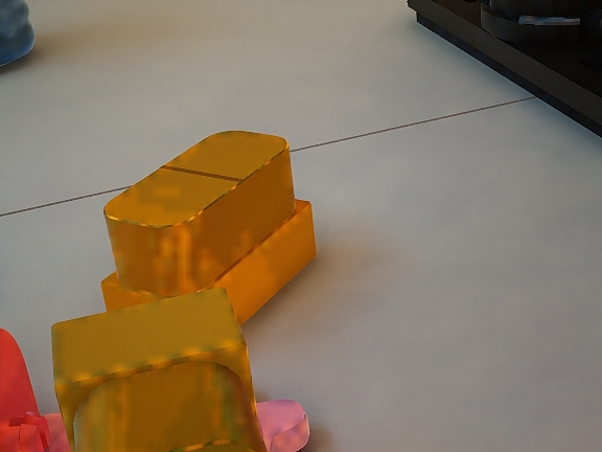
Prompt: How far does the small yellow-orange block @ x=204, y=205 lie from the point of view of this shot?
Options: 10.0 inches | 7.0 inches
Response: 10.0 inches

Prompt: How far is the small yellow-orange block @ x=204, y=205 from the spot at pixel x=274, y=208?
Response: 1.3 inches

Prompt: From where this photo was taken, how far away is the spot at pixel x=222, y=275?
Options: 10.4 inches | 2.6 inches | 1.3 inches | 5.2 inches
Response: 10.4 inches

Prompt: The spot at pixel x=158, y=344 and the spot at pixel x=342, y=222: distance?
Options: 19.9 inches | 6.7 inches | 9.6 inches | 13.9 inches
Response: 6.7 inches

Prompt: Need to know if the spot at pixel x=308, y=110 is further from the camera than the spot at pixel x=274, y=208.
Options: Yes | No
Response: Yes

